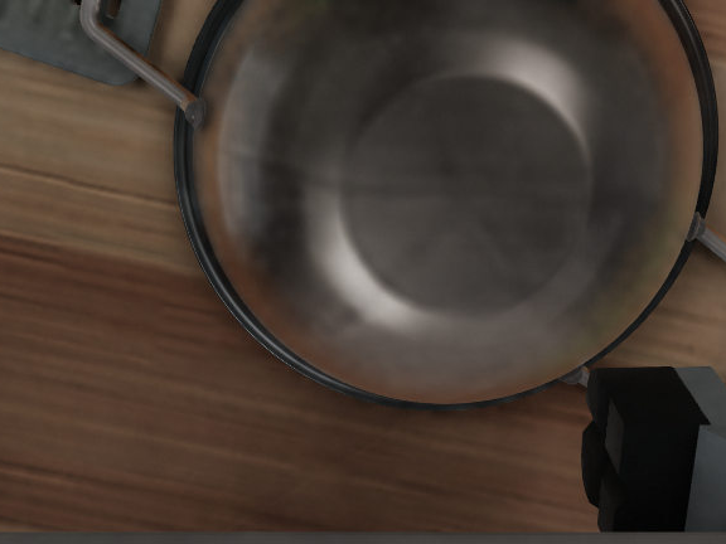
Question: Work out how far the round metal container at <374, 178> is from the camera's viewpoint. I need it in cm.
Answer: 15.5 cm.

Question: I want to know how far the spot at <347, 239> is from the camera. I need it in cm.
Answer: 15.8 cm.

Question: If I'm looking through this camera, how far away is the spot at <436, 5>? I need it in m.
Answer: 0.151 m.

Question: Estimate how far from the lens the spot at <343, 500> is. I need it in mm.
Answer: 206 mm.

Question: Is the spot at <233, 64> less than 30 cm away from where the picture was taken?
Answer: Yep.

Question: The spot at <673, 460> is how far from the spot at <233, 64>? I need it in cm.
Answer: 9.3 cm.

